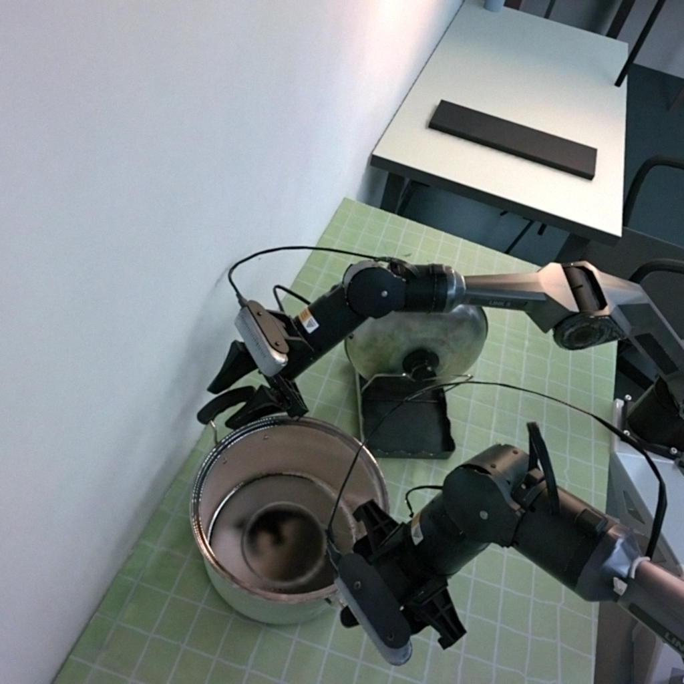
Query: What's the straight distance from pixel (115,510) over to pixel (359,545)?
a: 0.56 m
b: 0.27 m
Result: b
Query: What's the straight distance from pixel (409,459) over to pixel (488,289)?
a: 0.61 m
b: 0.32 m
Result: b
Query: What's the straight distance from pixel (366,176) over to pixel (113,672)?
a: 2.36 m
b: 0.29 m
c: 1.18 m
d: 0.59 m
Result: c
Query: If you measured from the camera, would pixel (409,459) or pixel (556,501) be closer?
a: pixel (556,501)
b: pixel (409,459)
Result: a
